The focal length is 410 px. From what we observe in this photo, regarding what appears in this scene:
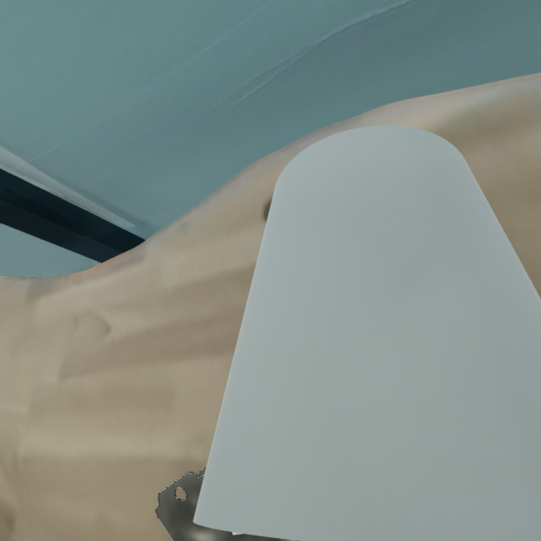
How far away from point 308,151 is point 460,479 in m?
0.16

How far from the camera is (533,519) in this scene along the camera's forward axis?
3.63 inches

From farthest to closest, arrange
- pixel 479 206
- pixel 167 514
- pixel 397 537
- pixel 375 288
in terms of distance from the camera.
pixel 167 514 > pixel 479 206 > pixel 375 288 > pixel 397 537

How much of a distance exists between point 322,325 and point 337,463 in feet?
0.14

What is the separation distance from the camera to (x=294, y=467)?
0.11 metres

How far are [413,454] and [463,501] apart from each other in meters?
0.01

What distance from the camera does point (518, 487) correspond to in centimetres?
9.6

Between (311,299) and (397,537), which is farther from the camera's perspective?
(311,299)

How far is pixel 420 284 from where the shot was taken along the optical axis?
0.13 metres

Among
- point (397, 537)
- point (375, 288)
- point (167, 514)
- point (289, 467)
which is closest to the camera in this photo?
point (397, 537)

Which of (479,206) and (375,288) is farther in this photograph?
(479,206)

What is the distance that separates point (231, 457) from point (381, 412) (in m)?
0.05

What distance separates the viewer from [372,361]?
120mm

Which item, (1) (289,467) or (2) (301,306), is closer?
(1) (289,467)

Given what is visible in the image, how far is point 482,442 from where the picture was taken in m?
0.10

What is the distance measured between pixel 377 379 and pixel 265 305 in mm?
59

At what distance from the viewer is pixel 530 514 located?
93mm

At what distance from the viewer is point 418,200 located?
0.527ft

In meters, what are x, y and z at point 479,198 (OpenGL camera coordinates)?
(0.091, 0.031, -0.178)

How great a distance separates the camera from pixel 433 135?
0.644 feet

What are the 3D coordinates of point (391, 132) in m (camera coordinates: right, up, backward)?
(0.056, 0.064, -0.191)

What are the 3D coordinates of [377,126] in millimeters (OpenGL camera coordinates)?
(51, 69, -195)
